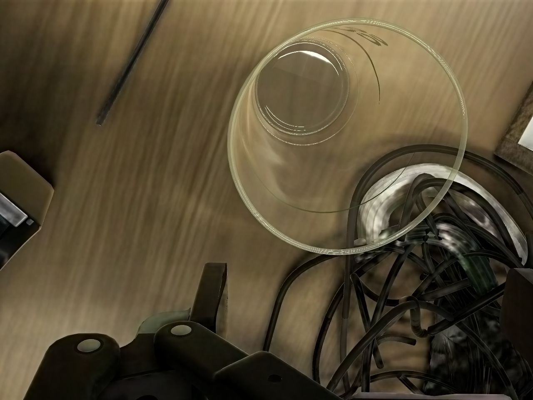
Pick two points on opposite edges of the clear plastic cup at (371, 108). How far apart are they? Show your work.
Physical size ≈ 9.4 cm
Endpoints: (263, 225), (430, 45)
Size in the image = √((430 − 263)² + (225 − 45)²) = 246 px
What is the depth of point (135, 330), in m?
0.35
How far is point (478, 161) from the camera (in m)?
0.32
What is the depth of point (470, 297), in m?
0.34
